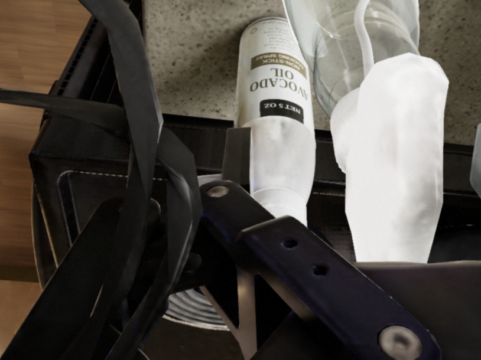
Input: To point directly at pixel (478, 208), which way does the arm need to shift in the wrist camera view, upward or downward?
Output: down
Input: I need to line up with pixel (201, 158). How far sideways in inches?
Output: 3.3 inches left
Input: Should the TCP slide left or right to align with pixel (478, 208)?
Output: right
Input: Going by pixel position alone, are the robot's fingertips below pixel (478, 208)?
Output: no
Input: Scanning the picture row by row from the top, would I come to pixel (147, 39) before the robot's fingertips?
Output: yes
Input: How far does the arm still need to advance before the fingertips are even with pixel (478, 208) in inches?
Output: 9.2 inches
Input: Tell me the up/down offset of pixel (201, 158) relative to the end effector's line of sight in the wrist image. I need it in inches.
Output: 4.9 inches down
